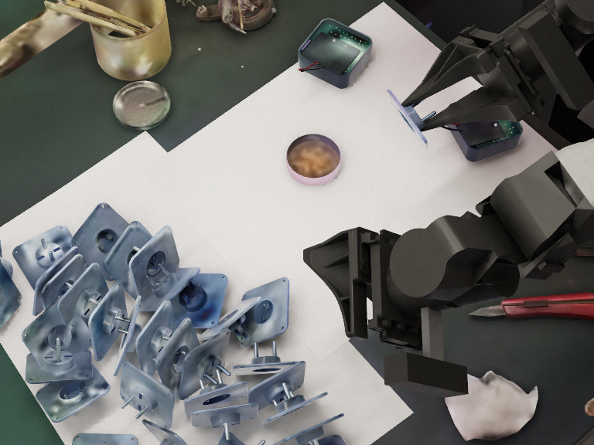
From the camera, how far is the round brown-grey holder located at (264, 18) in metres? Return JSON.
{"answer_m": 1.55}
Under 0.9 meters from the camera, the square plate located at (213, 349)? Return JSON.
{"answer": false}
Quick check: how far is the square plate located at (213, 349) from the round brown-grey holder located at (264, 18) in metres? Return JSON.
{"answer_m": 0.46}
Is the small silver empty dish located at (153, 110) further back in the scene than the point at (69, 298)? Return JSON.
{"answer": true}
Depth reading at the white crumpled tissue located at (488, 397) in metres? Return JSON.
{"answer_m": 1.30}
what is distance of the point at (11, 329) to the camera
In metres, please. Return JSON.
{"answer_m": 1.35}
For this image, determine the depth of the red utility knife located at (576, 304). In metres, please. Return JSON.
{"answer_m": 1.35}
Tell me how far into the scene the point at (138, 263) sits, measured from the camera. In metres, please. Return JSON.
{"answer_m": 1.32}
